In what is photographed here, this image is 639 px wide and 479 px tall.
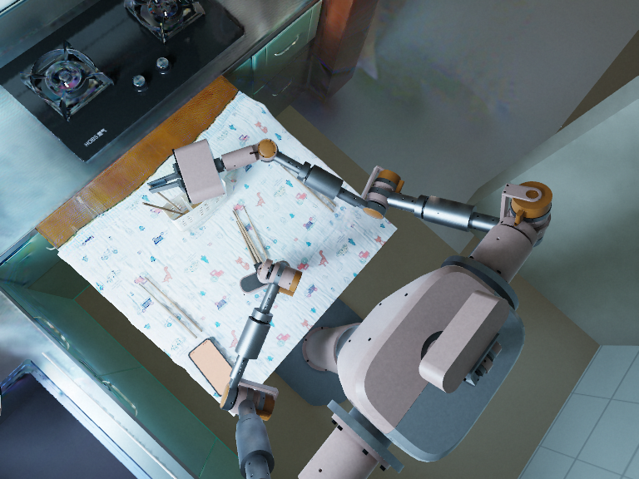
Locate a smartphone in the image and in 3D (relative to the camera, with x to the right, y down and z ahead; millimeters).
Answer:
(213, 367), at (-314, 378, 1252)

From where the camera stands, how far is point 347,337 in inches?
47.90

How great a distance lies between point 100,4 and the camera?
1.501 m

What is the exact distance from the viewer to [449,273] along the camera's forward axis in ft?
2.496

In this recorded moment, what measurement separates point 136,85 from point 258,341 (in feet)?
3.215

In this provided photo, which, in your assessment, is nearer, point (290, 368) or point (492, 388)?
point (492, 388)

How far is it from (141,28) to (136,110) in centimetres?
32.1

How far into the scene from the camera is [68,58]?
1.435 m

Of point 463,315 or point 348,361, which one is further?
point 348,361

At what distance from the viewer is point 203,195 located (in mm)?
1017

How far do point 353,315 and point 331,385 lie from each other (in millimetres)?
352

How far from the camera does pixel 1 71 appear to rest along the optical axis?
54.68 inches

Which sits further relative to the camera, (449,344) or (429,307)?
(429,307)

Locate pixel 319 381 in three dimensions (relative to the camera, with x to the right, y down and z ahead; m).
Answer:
(0.002, 0.684, 2.042)

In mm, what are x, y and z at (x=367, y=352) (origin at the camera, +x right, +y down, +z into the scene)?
(82, 193, 725)

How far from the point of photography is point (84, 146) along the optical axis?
1373 mm

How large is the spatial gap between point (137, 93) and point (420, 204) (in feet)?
3.400

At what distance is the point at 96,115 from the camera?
1.403m
